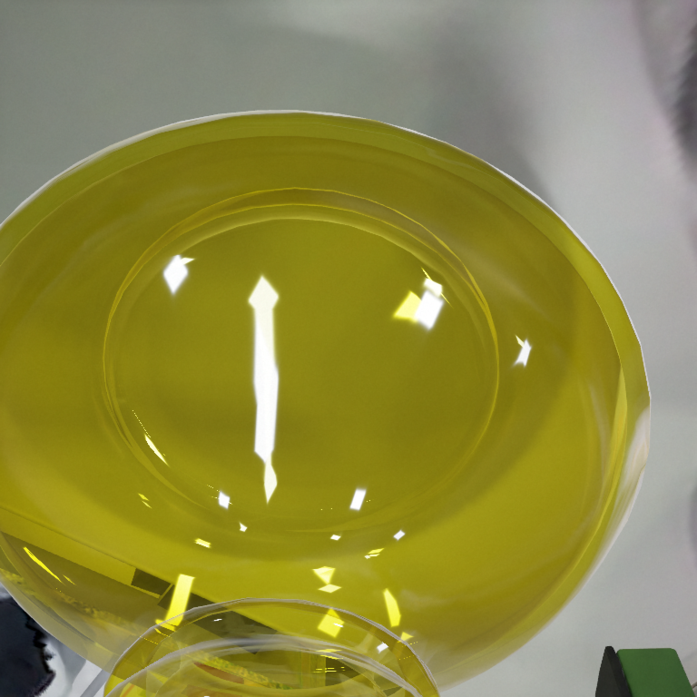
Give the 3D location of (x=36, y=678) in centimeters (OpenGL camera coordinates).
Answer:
(-38.0, -40.2, -91.8)

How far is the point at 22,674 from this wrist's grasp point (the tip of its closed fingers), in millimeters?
953

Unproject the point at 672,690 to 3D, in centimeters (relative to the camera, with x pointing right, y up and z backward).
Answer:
(3.7, -3.9, -8.6)

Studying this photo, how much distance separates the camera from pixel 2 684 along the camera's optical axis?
0.88 meters

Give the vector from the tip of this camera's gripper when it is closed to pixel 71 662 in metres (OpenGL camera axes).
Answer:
(-0.349, -0.363, -0.868)

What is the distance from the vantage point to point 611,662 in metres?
0.09

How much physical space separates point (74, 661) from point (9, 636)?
99 millimetres

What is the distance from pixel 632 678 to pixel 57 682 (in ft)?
3.30

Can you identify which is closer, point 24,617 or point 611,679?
point 611,679

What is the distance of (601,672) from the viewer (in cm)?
9.4

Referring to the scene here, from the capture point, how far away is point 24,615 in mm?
944

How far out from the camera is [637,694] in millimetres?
86

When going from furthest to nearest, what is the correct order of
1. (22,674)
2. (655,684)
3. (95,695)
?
1. (95,695)
2. (22,674)
3. (655,684)

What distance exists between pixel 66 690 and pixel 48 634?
0.08 meters

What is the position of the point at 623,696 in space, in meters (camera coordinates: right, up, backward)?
(0.031, -0.040, -0.086)

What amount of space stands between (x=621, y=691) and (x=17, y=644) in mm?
998

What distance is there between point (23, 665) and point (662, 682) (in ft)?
3.27

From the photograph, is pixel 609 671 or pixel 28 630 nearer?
pixel 609 671

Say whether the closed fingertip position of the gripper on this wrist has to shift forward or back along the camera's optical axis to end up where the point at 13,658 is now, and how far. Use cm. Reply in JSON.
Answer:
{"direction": "forward", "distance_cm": 80.4}

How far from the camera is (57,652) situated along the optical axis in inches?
37.33

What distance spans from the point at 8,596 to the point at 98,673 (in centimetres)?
20.0

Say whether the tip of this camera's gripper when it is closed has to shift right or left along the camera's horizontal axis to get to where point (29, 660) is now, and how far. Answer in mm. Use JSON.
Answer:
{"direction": "left", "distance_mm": 378}

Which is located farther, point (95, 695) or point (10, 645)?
point (95, 695)

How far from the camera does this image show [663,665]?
3.53 inches

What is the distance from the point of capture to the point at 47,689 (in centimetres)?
92.1

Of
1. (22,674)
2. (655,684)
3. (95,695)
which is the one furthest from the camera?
(95,695)

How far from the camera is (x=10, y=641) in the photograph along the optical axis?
0.92 m
